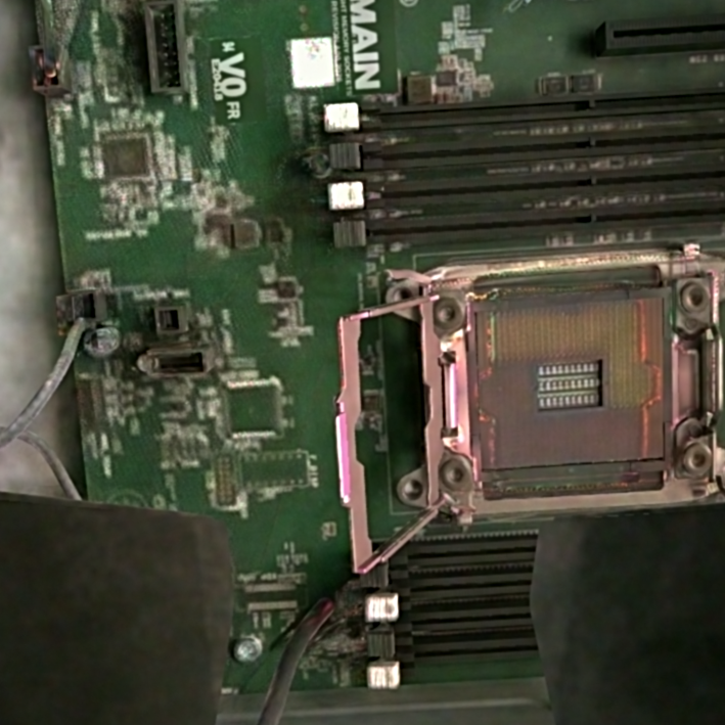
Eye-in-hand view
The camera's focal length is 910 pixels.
**Question:** depth from camera for the surface at (284, 143)
**Answer:** 25.5 cm

**Question:** What distance separates the surface at (213, 266) from the surface at (139, 605)?
**Answer:** 20.9 cm

**Question:** Distance, the surface at (708, 296) to the surface at (696, 380)?
**Answer:** 2.5 cm

**Question:** The surface at (139, 605) is it farther from camera than the surface at (213, 266)? Write 1 for yes and 0 for no.
**Answer:** 0

**Question:** Tell me the distance from the camera to the surface at (708, 296).
**Answer:** 25.5 cm

**Question:** Let me check the distance from the surface at (491, 703) to the surface at (284, 143).
**Answer:** 17.4 cm

**Question:** depth from camera for the surface at (193, 496)
**Answer:** 26.8 cm

